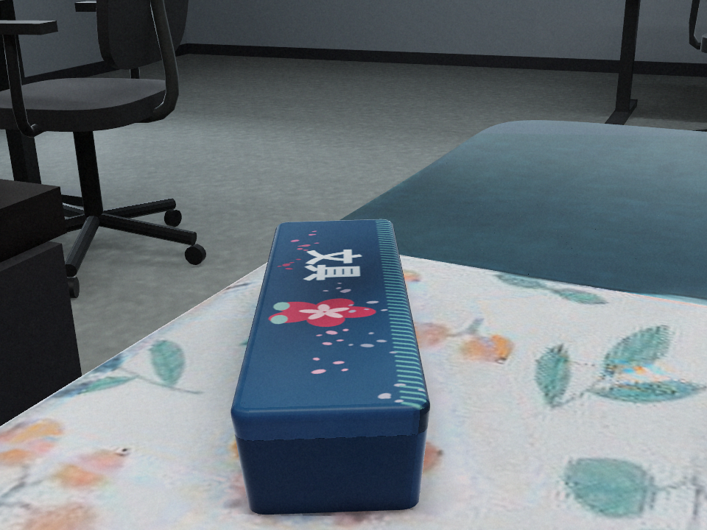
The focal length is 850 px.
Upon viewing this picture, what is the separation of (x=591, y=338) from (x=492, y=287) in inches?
2.52

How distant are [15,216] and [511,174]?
32.1 centimetres

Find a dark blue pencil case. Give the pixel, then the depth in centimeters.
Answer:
(341, 486), 24.2 centimeters

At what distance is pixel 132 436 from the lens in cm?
28.6

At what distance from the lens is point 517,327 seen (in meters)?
0.36

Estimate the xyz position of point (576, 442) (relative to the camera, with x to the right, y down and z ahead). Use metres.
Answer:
(0.073, 0.058, 0.279)

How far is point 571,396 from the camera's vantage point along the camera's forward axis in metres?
0.31

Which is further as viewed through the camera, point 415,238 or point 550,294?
point 415,238

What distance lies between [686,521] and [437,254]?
223 millimetres

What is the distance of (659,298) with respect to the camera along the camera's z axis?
38.5 centimetres

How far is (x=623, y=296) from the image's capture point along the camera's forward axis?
388mm

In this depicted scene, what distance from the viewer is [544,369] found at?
1.064ft

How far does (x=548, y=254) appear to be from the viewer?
1.446 ft

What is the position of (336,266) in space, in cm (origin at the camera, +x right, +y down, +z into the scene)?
(-0.7, 0.0, 33.0)

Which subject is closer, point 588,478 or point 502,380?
point 588,478

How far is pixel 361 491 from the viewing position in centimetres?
24.3

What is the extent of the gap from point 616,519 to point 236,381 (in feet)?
0.47

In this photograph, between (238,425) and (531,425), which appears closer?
(238,425)
